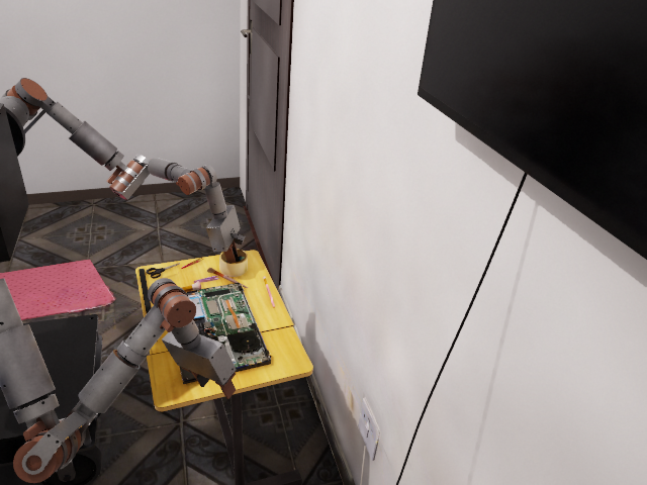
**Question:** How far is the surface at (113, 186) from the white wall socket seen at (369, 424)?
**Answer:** About 1.05 m, straight-line.

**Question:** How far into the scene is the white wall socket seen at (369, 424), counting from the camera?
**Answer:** Depth: 1.52 m.

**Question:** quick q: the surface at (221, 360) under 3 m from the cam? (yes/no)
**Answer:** Yes.

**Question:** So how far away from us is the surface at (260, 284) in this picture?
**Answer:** Approximately 1.71 m.

